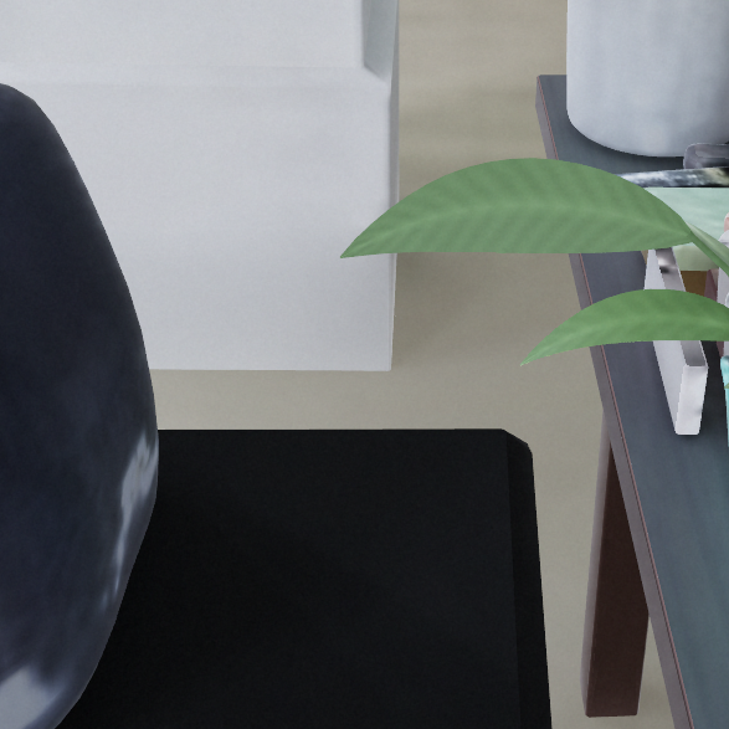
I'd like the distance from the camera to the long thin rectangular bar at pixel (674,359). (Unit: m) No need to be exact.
Roughly 0.92 metres
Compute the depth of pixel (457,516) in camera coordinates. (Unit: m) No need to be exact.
Roughly 1.23 metres
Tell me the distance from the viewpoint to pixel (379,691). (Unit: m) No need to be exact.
Roughly 1.09 metres
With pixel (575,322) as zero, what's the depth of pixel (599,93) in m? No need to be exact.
Roughly 0.56 metres
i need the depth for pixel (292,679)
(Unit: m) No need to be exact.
Roughly 1.10 metres
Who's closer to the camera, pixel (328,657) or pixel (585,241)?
Pixel (585,241)
